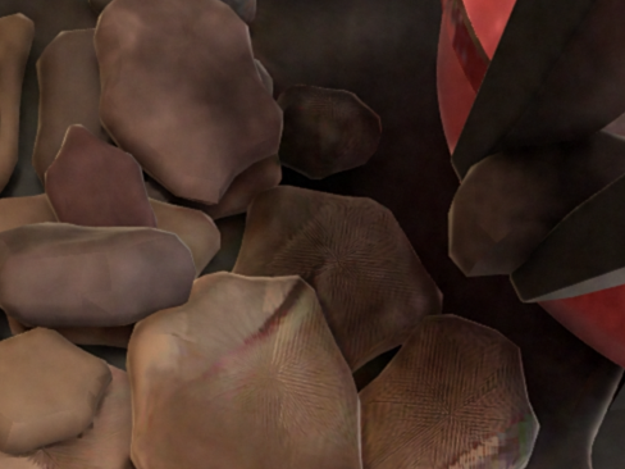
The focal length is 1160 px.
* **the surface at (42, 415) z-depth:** 5.9 inches.
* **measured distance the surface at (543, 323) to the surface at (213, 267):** 2.6 inches.
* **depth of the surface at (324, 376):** 6.6 inches.
